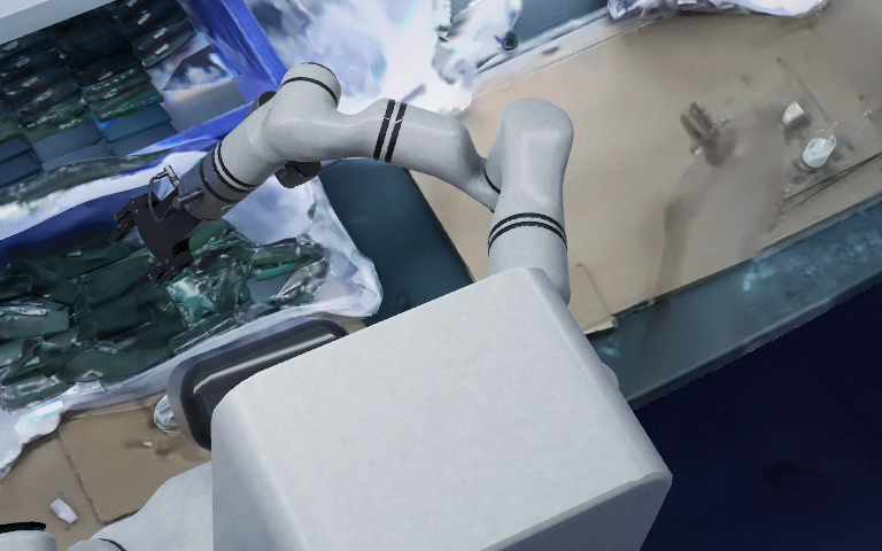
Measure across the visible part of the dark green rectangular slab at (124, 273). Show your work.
Real span ≈ 8.0 cm
Edge pixels: (87, 292), (152, 260)
Span in pixels = √((152 - 87)² + (292 - 260)²) = 72 px
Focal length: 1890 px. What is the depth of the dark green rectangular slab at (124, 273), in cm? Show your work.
Depth = focal length · real span / span in pixels = 1890 · 8.0 / 72 = 210.0 cm
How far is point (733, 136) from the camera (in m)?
2.29
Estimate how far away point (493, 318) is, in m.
1.10
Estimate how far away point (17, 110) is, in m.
2.19
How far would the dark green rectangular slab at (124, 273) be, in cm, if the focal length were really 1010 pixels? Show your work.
Depth = focal length · real span / span in pixels = 1010 · 8.0 / 72 = 112.2 cm
